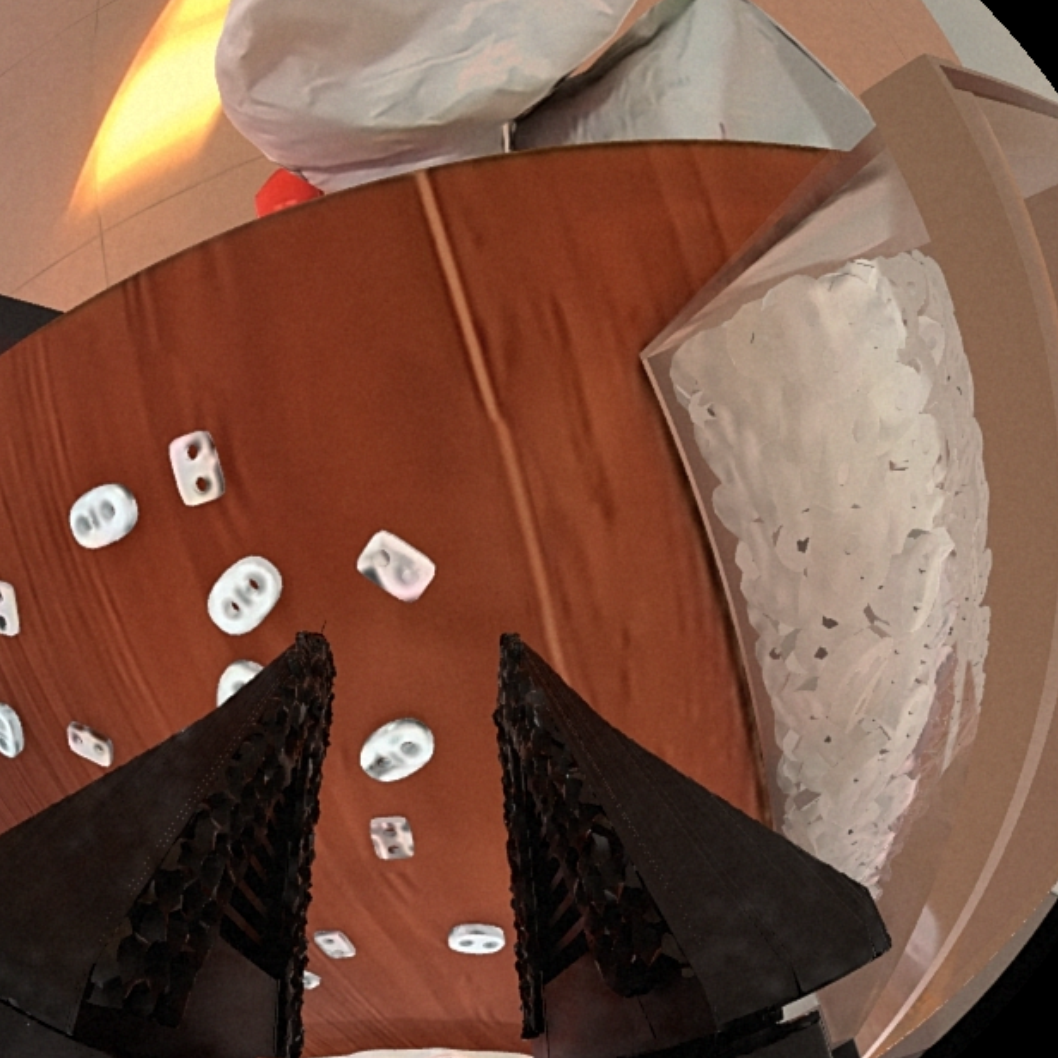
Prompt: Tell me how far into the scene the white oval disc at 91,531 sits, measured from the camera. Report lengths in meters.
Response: Roughly 0.115 m from the viewpoint.

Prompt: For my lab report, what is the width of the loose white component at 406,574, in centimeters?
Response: 1.8 cm

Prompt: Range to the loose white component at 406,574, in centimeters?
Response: Its depth is about 12.6 cm.

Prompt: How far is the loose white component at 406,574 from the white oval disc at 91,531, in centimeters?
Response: Somewhere around 8.9 cm.

